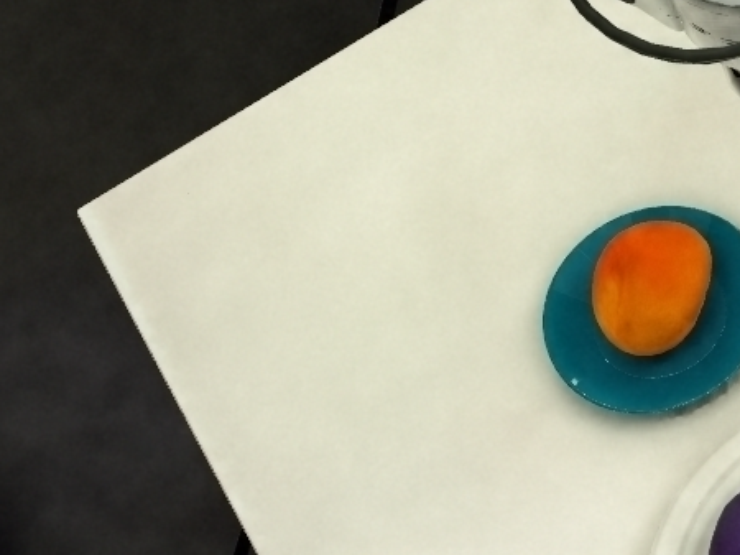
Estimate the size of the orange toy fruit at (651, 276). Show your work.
Real span ≈ 5.8 cm
Edges: (627, 352), (670, 222)
Span in the image = sqrt((670 - 627)^2 + (352 - 222)^2) = 137 px
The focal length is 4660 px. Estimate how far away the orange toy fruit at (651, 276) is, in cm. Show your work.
Depth = focal length * real span / span in the image = 4660 * 5.8 / 137 = 197.3 cm
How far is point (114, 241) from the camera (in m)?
2.063
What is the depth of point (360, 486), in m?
1.964
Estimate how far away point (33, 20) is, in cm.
313.1
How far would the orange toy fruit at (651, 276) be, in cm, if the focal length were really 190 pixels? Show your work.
Depth = focal length * real span / span in the image = 190 * 5.8 / 137 = 8.0 cm
